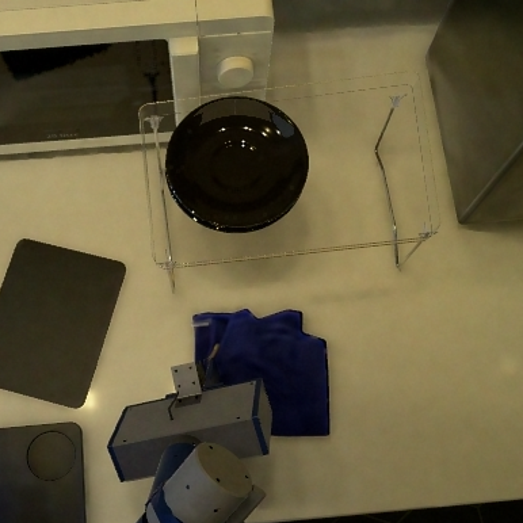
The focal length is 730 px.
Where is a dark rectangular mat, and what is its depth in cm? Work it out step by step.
Location: (16, 346)
Edge pixels: (25, 395), (71, 249)
Apparent span = sqrt((71 - 25)^2 + (395 - 249)^2) = 153 px
Real span ≈ 19.8 cm
Distance = focal length * real span / apparent span = 730 * 19.8 / 153 = 94.5 cm
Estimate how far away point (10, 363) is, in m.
0.92
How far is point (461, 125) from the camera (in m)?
0.91
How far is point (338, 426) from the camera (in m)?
0.90
